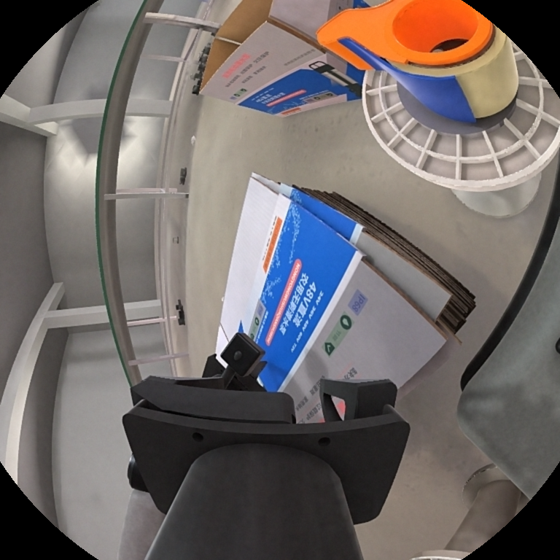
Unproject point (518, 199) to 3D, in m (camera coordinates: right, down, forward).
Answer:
(0.334, -0.113, 0.181)

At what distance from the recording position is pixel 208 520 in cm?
2.8

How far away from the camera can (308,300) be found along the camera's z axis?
292 millimetres

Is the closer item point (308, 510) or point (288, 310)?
point (308, 510)

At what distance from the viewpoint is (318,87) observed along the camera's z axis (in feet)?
1.223

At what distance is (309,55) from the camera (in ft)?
0.827

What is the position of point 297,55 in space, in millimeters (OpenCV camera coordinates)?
(31, -385, 260)

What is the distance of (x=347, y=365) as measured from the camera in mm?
241

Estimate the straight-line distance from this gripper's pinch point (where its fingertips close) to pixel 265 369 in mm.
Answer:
268

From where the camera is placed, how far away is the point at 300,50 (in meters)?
0.244

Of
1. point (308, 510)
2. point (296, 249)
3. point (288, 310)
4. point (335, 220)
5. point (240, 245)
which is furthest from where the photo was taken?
point (240, 245)

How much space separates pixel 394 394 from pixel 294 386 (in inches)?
10.75

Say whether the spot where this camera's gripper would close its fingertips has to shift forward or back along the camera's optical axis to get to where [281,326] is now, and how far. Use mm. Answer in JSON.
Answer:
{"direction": "forward", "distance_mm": 191}

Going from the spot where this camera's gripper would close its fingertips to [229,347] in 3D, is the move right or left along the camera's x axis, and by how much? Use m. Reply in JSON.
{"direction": "left", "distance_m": 0.057}

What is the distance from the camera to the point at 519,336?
0.373 ft

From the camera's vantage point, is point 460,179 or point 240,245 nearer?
point 460,179

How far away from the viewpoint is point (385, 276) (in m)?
0.208

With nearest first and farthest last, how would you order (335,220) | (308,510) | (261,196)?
(308,510), (335,220), (261,196)

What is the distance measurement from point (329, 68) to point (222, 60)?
1.314ft

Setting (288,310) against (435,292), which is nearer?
(435,292)

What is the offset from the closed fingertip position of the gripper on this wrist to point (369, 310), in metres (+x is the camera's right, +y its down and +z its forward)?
(0.094, -0.050, 0.054)

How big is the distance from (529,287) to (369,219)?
0.311 m

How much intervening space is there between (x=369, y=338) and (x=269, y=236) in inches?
8.61

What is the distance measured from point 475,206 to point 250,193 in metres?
0.383

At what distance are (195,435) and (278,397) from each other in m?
0.035

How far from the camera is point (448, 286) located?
268 millimetres

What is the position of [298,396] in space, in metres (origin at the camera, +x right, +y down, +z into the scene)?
(0.029, 0.181, 0.327)
